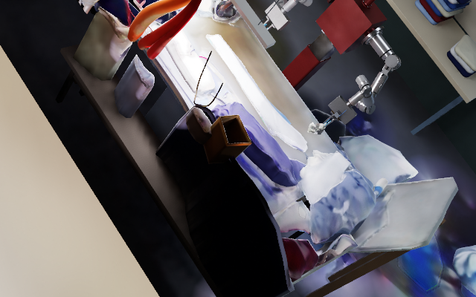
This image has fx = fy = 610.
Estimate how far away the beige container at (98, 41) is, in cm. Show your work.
Actual span ≈ 24.3 cm
Opposite edges: (84, 34), (124, 56)
Span in the image = √((124 - 84)² + (56 - 34)²) = 46 px
Depth = focal length · actual span / span in the image = 610 · 24.3 / 46 = 322.2 cm
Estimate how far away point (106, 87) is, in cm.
350.7
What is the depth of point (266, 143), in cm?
319.1
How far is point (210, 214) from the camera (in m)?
3.122
